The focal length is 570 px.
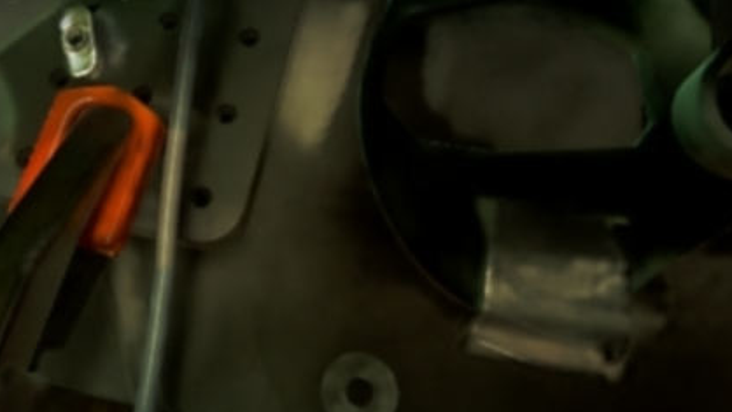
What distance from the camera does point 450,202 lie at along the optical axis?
0.163 m

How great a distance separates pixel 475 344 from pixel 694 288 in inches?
2.51

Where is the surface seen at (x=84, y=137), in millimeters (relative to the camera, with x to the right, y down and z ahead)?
(-73, -18, 139)

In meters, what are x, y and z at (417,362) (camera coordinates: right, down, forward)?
(0.012, 0.041, 0.159)

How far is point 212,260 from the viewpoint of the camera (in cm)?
16.1

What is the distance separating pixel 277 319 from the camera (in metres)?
0.158

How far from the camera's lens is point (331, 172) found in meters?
0.170

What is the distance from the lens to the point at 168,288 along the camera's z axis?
137 mm

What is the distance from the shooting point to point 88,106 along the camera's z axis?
0.146 metres

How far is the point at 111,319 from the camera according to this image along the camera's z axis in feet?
0.506

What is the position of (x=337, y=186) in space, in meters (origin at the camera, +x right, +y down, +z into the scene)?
(-0.010, -0.006, 0.169)

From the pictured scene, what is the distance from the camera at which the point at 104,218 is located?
139 millimetres

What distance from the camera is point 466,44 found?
18.4 cm

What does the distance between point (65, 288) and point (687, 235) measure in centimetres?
17.3
